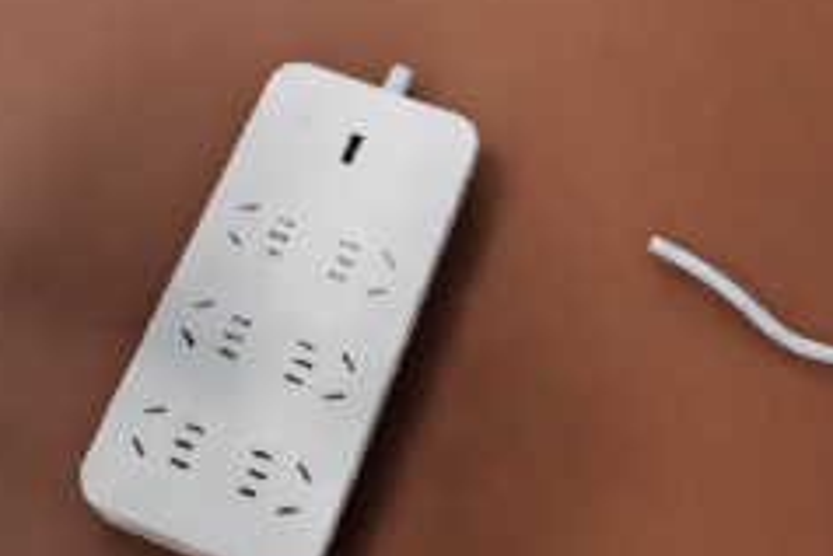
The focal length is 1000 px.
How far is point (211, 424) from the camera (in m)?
0.344
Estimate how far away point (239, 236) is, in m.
0.370
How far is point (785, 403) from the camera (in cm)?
37.5
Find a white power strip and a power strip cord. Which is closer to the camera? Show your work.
White power strip: at (176, 449), depth ≈ 34.1 cm
Power strip cord: at (673, 257), depth ≈ 38.2 cm
Comparison: 34.1 < 38.2
Closer to the camera: white power strip
